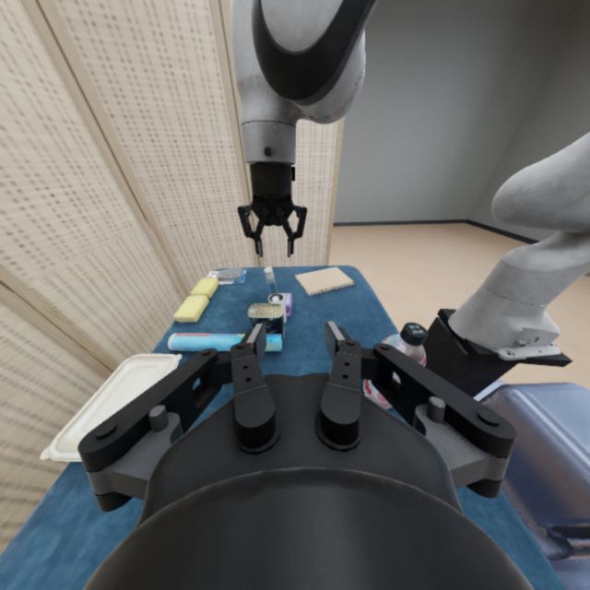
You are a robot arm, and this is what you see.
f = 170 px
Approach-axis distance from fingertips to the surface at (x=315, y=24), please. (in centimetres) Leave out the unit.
4.0
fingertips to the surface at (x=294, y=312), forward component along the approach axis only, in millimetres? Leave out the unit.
428
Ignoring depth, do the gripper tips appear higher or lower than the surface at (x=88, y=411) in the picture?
higher
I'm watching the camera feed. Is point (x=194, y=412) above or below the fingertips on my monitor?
below
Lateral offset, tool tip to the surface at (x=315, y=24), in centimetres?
1.7 to the right
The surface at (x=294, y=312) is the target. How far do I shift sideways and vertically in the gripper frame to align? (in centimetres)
0.3 to the right, 12.1 down
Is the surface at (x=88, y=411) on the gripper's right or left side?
left
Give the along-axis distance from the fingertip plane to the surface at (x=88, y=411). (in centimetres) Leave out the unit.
12.2
